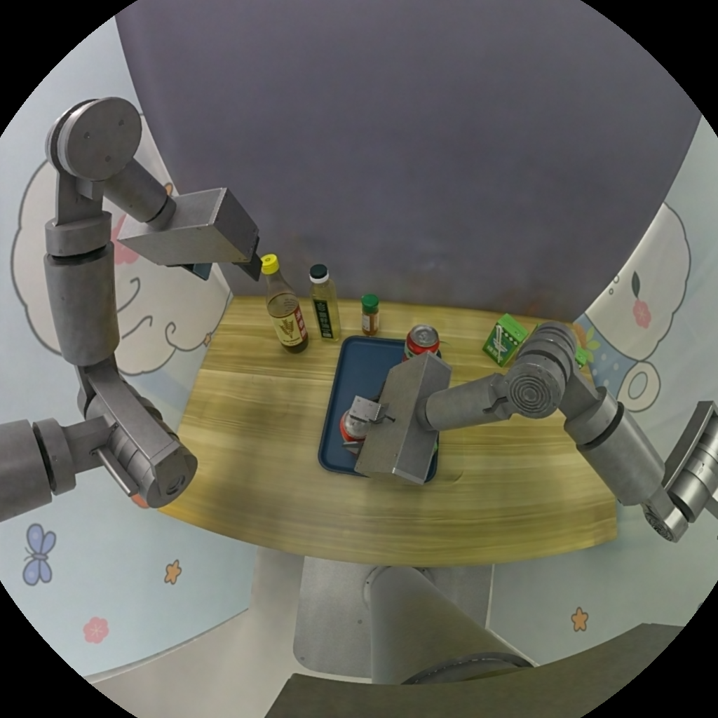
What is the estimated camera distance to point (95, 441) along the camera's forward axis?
16.3cm

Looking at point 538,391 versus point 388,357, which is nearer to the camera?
point 538,391

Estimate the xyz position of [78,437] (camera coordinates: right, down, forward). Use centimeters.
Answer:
(-21.8, 6.1, 14.5)

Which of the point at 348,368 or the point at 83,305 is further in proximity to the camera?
the point at 348,368

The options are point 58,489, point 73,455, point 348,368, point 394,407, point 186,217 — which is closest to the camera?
point 58,489

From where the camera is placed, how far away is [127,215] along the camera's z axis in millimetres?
234

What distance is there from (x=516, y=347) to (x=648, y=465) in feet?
1.302

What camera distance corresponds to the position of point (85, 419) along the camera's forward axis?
7.64 inches

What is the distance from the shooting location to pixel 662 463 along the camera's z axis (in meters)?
0.152

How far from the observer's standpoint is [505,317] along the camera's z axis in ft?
1.776

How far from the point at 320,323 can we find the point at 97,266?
0.465 m

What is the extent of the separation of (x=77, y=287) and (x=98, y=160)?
0.089 meters

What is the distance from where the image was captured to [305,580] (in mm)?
631

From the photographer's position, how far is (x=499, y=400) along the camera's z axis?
231 millimetres

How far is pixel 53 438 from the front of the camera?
4.70 inches

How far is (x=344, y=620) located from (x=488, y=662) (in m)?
0.651

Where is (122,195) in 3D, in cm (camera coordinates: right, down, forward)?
(-19.8, -13.7, 15.9)
